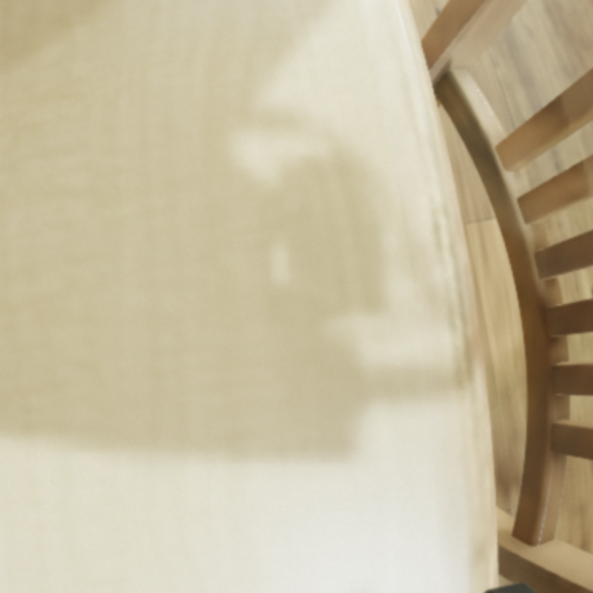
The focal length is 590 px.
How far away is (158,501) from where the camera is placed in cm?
19.8

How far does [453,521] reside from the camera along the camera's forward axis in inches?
7.93

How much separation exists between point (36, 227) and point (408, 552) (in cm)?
18.3

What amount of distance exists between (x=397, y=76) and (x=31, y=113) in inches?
5.82

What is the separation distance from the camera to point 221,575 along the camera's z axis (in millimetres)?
196

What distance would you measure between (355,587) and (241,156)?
0.538ft

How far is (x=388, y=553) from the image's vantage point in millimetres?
199

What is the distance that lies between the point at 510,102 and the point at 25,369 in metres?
1.063

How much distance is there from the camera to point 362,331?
20.7cm

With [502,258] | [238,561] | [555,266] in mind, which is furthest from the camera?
[502,258]

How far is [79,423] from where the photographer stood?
199mm

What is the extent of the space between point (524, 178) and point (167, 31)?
1.135ft

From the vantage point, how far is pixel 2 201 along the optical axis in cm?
20.6

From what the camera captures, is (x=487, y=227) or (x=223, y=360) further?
(x=487, y=227)

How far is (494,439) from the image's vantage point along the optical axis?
0.977 m

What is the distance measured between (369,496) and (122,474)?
8.7 cm

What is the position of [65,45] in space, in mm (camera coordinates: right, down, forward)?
(-94, -103, 214)

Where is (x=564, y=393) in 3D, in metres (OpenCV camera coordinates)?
(0.209, 0.079, 0.427)

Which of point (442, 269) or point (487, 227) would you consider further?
point (487, 227)

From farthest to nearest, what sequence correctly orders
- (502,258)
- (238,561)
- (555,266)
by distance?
(502,258) > (555,266) > (238,561)

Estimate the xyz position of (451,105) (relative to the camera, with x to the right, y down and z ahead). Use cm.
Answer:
(14.1, -16.3, 49.0)

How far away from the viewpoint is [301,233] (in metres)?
0.210
